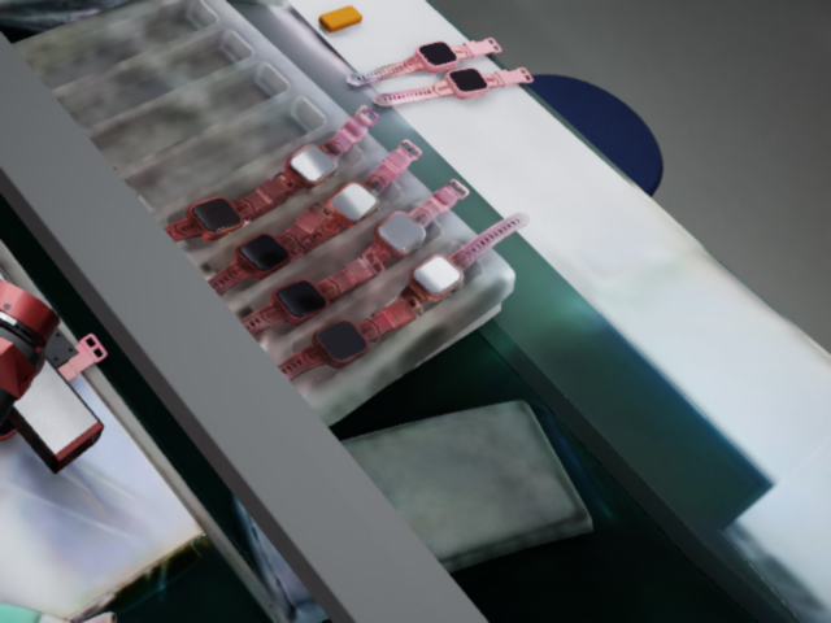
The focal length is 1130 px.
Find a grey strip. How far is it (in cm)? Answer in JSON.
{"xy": [90, 371], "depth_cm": 104.1}
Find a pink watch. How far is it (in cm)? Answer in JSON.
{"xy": [361, 207], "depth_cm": 119.8}
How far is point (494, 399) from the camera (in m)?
1.161
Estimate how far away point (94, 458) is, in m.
1.007
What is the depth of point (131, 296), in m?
0.492
